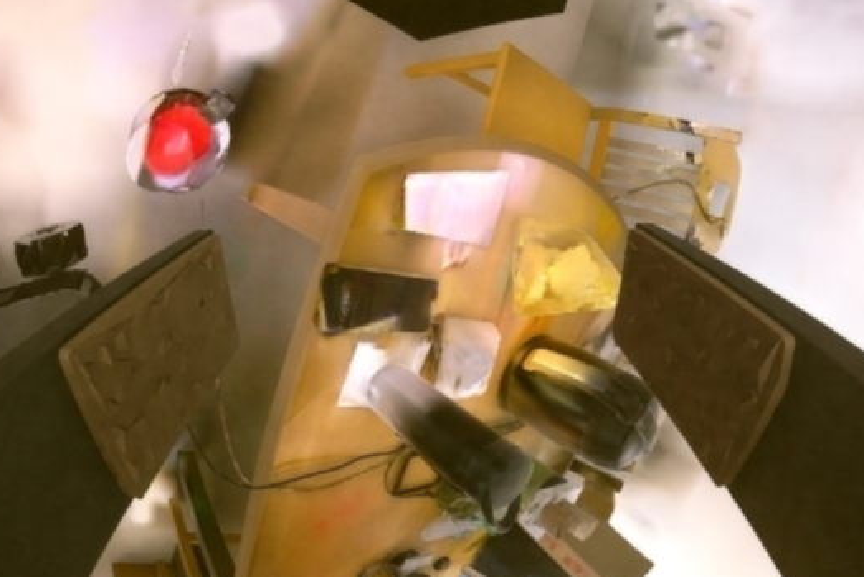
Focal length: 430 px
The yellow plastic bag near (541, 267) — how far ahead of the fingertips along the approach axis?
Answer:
about 15.6 in
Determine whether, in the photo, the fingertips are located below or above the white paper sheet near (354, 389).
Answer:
above
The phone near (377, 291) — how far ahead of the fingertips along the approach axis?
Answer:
about 14.0 in
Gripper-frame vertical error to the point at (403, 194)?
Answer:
down: 2.3 in
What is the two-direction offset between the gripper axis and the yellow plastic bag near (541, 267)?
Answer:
right: 5.7 in / down: 5.8 in
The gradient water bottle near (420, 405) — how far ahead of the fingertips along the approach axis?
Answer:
about 11.2 in
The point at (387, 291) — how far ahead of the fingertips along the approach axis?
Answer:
about 14.3 in
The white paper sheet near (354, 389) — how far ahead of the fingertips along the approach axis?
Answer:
about 13.3 in
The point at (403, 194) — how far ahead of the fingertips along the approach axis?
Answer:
about 15.3 in
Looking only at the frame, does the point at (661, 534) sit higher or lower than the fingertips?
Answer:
lower
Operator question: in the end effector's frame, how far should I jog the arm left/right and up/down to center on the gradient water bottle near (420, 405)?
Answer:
left: 0.1 in / down: 10.3 in
